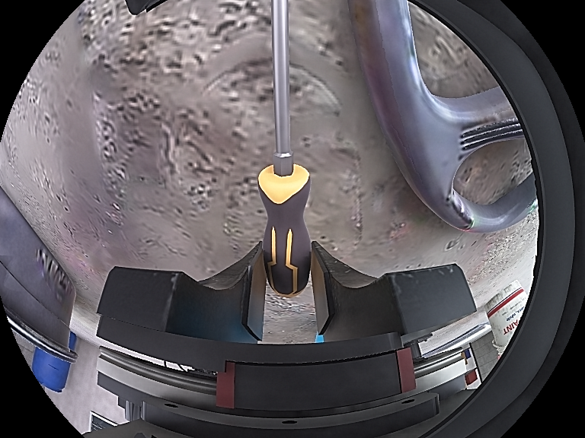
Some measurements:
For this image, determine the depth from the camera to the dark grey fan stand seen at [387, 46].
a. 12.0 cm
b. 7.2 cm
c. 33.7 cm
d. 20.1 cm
b
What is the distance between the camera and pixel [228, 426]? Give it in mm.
17 mm
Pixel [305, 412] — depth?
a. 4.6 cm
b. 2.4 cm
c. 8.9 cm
b
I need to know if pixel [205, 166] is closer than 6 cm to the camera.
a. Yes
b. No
b
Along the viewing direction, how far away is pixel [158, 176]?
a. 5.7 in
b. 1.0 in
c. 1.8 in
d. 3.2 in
a
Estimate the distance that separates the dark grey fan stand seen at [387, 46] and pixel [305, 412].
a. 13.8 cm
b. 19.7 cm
a
